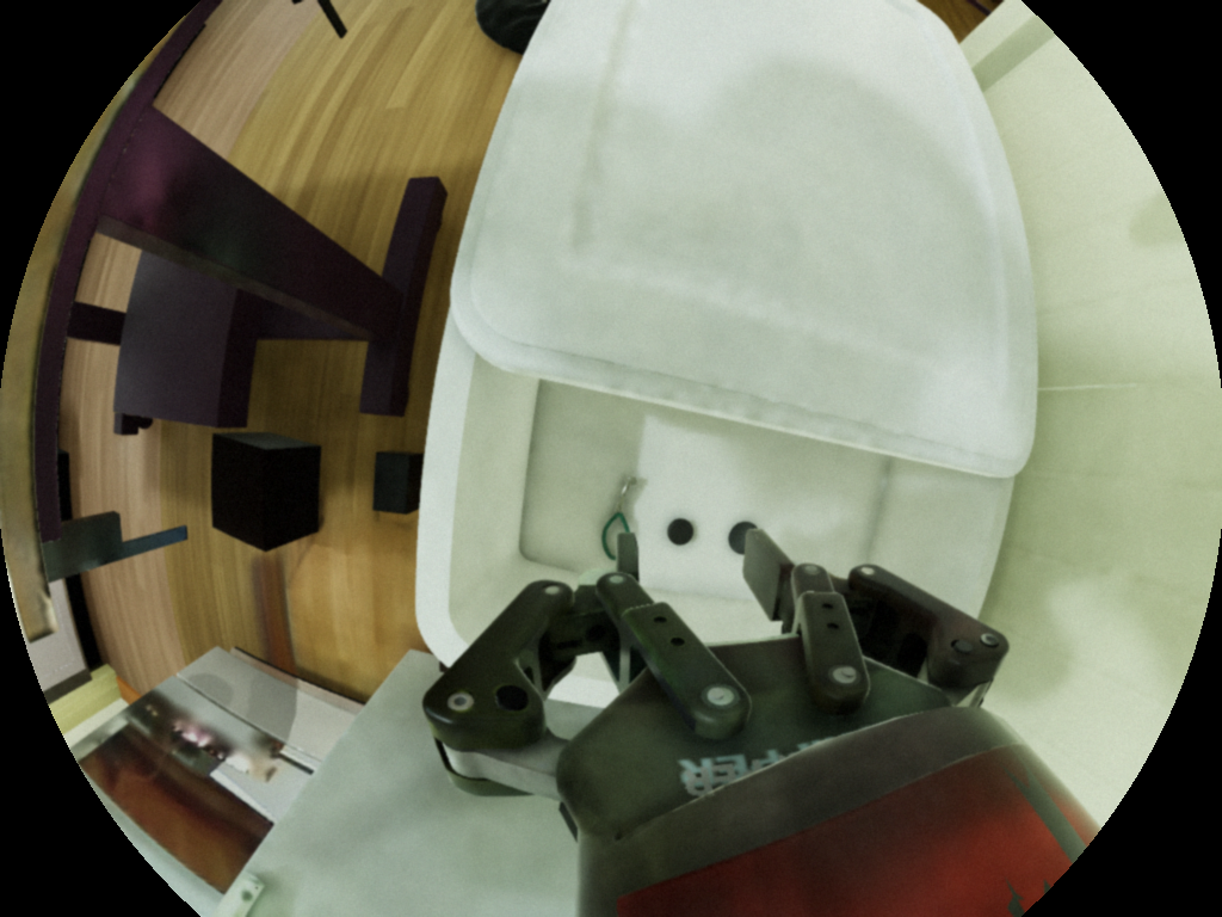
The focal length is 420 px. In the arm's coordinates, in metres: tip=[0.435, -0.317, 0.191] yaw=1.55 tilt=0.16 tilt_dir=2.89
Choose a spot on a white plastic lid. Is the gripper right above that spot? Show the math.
White plastic lid: at (903, 295)
Where the gripper would land: (641, 492)
Gap right in the image: about 0.146 m
Gap up in the image: about 0.134 m
Image right, in the arm's axes = (cos(yaw), sin(yaw)) = (cos(1.55), sin(1.55)) = (0.021, 1.000)
Image up, in the arm's axes = (-sin(yaw), cos(yaw)) = (-1.000, 0.021)
Move = gap right * image right + gap up * image up = 0.146 * (0.021, 1.000) + 0.134 * (-1.000, 0.021) = (-0.131, 0.149) m
Goal = tip + move = (0.435, -0.317) + (-0.131, 0.149) = (0.304, -0.168) m
Distance to move = sqrt((-0.131)^2 + 0.149^2) = 0.198 m
Lined up (within 0.02 m)? 0.198 >= 0.02, so no
